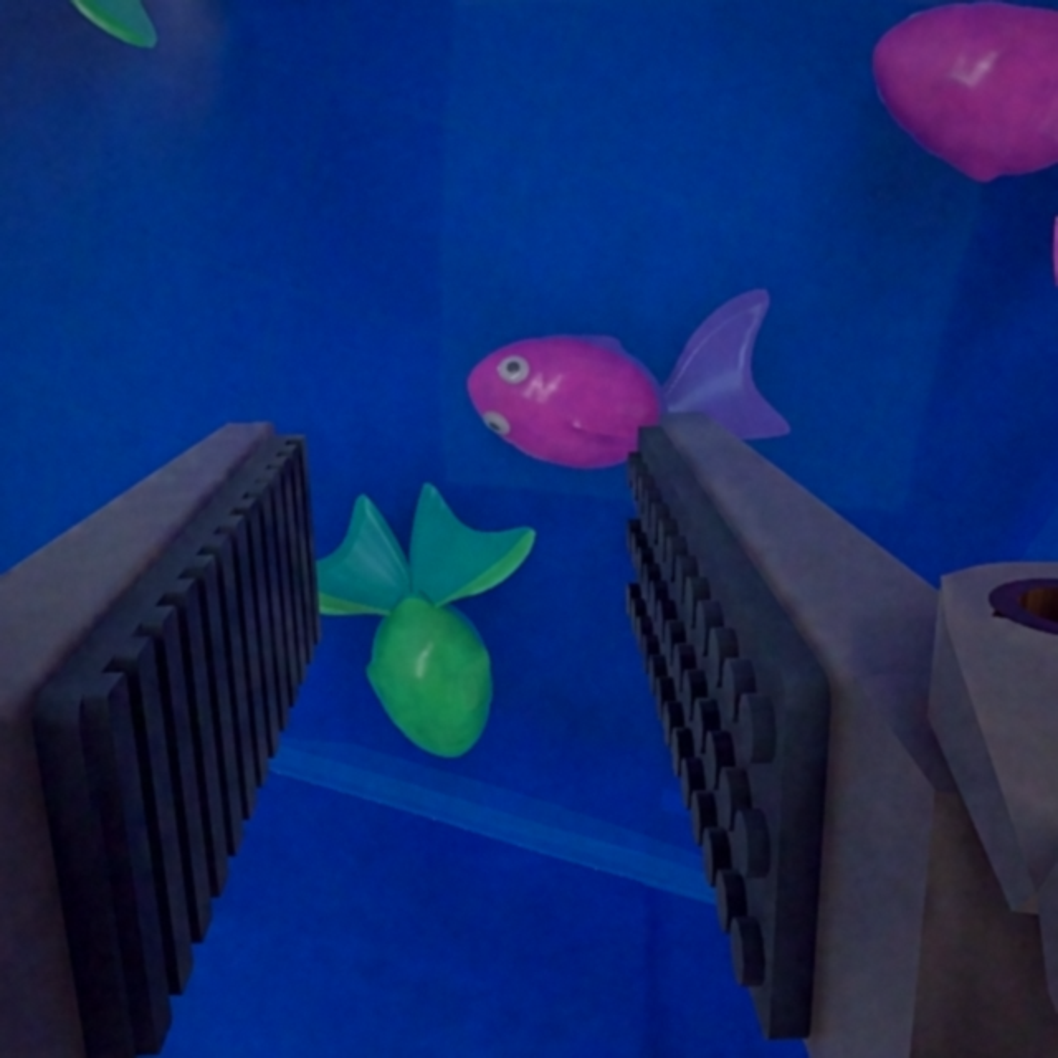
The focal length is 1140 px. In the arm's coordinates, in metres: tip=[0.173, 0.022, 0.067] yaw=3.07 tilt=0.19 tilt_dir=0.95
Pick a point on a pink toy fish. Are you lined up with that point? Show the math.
Pink toy fish: pixel (994, 106)
Where the gripper would land: (509, 389)
Offset right in the picture ≈ 0.051 m
Offset up in the picture ≈ 0.032 m
Picture right, in the arm's axes = (cos(yaw), sin(yaw)) = (cos(3.07), sin(3.07)) = (-0.997, 0.072)
Picture up, in the arm's axes = (-sin(yaw), cos(yaw)) = (-0.072, -0.997)
Move = offset right * picture right + offset up * picture up = 0.051 * (-0.997, 0.072) + 0.032 * (-0.072, -0.997) = (-0.053, -0.028) m
New position = tip + move = (0.173, 0.022) + (-0.053, -0.028) = (0.120, -0.006) m
Length of the move = sqrt((-0.053)^2 + (-0.028)^2) = 0.060 m
Lined up (within 0.02 m)? 0.060 >= 0.02, so no
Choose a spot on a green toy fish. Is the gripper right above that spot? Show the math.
Green toy fish: pixel (412, 668)
Where the gripper would land: (509, 389)
Offset right in the picture ≈ -0.014 m
Offset up in the picture ≈ -0.040 m
Picture right, in the arm's axes = (cos(yaw), sin(yaw)) = (cos(3.07), sin(3.07)) = (-0.997, 0.072)
Picture up, in the arm's axes = (-sin(yaw), cos(yaw)) = (-0.072, -0.997)
Move = offset right * picture right + offset up * picture up = -0.014 * (-0.997, 0.072) + (-0.040) * (-0.072, -0.997) = (0.017, 0.039) m
New position = tip + move = (0.173, 0.022) + (0.017, 0.039) = (0.190, 0.061) m
Length of the move = sqrt(0.017^2 + 0.039^2) = 0.043 m
Lined up (within 0.02 m)? 0.043 >= 0.02, so no
